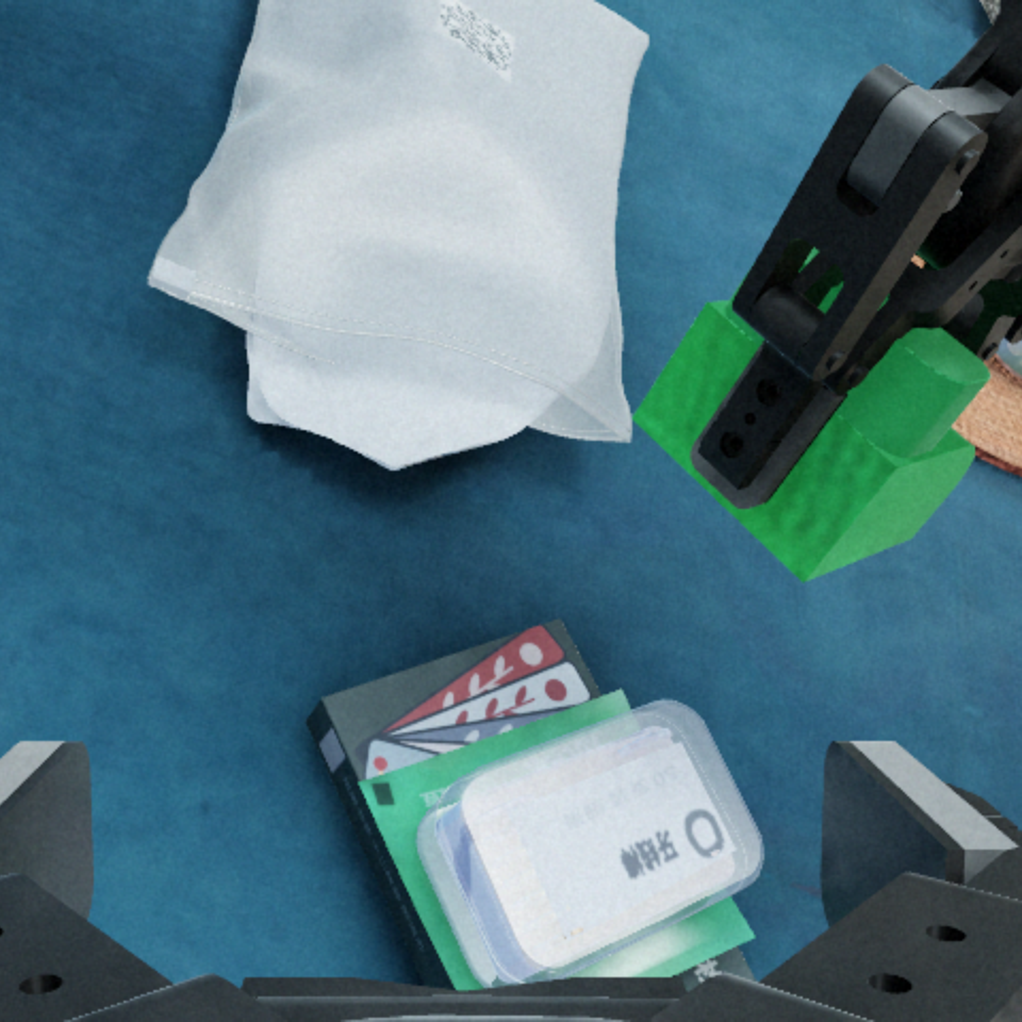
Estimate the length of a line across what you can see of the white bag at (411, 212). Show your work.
Physical span ≈ 16.3 cm
Edges: (187, 203), (615, 221)
Apparent span = √((615 − 187)² + (221 − 203)²) = 428 px
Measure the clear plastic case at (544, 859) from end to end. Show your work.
Physical span ≈ 9.4 cm
Edges: (442, 910), (729, 770)
Apparent span = √((729 − 442)² + (910 − 770)²) = 319 px
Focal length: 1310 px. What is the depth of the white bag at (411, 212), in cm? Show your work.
Distance = focal length × physical span / apparent span = 1310 × 16.3 / 428 = 49.9 cm
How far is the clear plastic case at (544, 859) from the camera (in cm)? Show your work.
Distance = focal length × physical span / apparent span = 1310 × 9.4 / 319 = 38.6 cm
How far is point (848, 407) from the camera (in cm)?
30.3
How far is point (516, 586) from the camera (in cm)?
47.3
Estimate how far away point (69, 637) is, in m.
0.40
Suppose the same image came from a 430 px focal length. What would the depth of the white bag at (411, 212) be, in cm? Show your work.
Distance = focal length × physical span / apparent span = 430 × 16.3 / 428 = 16.4 cm
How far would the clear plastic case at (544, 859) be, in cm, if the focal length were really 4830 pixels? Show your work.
Distance = focal length × physical span / apparent span = 4830 × 9.4 / 319 = 142.3 cm
